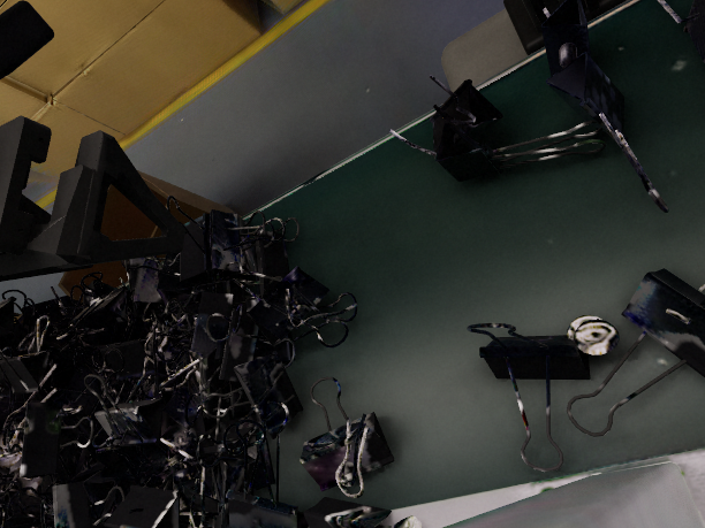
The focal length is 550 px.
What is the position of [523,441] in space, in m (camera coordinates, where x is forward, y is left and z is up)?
(0.318, -0.096, -0.100)

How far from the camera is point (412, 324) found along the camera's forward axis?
372 millimetres

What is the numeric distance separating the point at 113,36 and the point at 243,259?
4.927 feet

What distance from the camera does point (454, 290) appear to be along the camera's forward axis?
362mm

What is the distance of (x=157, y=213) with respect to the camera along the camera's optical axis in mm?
302

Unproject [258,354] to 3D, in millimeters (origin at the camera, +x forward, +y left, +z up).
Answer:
(414, 71, -68)

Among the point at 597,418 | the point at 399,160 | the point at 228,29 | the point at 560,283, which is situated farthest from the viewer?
the point at 228,29

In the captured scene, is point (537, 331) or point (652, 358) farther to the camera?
point (537, 331)

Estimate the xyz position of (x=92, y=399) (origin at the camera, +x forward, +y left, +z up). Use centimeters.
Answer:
(44.8, 21.3, -11.1)

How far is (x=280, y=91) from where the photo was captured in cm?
161.4

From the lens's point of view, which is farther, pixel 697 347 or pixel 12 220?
pixel 697 347

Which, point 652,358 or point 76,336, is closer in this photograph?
point 652,358

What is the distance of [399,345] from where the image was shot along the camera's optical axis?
374mm

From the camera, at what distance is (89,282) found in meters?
1.386

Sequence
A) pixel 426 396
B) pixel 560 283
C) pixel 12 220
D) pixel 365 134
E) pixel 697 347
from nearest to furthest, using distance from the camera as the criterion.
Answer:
1. pixel 12 220
2. pixel 697 347
3. pixel 560 283
4. pixel 426 396
5. pixel 365 134

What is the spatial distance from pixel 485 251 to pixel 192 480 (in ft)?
0.840

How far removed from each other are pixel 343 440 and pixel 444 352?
8.3 centimetres

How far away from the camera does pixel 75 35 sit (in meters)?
1.594

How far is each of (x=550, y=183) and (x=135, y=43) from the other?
5.433 ft

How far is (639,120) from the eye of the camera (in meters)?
0.324

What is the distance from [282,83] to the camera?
1.617 m

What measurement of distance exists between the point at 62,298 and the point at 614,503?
1.797 feet

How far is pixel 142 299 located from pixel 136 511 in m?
0.157
